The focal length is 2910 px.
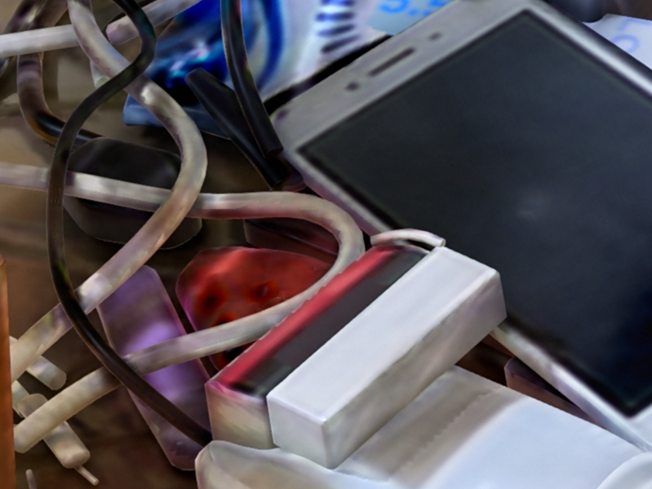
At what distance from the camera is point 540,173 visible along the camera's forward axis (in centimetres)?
62.9

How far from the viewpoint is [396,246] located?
59.1 cm

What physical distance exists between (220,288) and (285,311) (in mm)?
38

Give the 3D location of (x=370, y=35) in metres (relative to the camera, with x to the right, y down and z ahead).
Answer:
(0.010, -0.049, 0.688)

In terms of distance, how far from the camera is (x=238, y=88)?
0.653 m

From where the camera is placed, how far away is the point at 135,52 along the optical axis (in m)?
0.722

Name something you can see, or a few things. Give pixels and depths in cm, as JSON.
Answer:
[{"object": "white squeeze bottle", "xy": [410, 487], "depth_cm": 55.0}]

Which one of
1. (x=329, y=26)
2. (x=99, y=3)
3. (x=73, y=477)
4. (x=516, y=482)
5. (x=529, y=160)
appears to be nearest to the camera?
(x=516, y=482)

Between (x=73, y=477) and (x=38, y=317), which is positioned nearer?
(x=73, y=477)

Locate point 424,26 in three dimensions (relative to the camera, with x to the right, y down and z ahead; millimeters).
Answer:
(23, -50, 674)

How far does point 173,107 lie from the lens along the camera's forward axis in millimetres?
645

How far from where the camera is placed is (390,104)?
0.656 metres

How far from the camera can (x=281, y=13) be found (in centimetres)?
70.1

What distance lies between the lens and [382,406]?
56.0 cm

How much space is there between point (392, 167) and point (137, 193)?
2.23 inches

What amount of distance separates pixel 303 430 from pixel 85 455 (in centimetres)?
6.2

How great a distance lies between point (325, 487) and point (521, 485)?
37mm

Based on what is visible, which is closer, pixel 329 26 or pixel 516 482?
pixel 516 482
